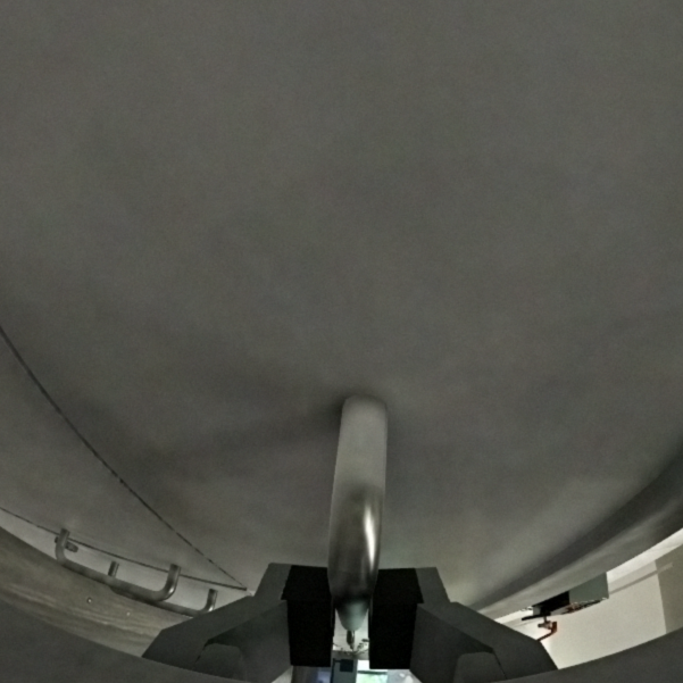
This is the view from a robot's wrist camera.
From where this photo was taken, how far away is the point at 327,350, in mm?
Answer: 58 millimeters
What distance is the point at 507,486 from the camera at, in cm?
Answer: 8.5 centimeters
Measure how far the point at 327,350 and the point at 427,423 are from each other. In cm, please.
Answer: 2.4 centimeters
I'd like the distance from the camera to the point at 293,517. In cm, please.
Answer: 11.0 centimeters
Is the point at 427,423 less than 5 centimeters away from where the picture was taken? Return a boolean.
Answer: false
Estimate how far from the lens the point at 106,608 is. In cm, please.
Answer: 87.0 centimeters
